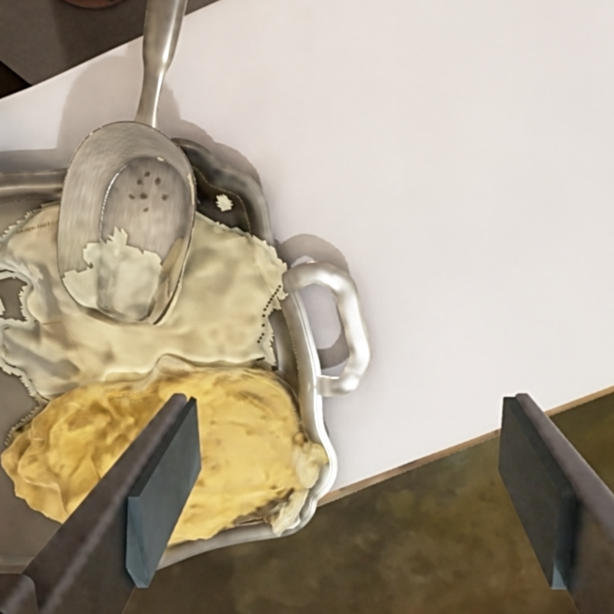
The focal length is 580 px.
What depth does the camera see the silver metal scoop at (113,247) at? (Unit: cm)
43.9
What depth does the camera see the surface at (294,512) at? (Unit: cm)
48.0
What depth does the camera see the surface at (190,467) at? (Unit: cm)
14.8
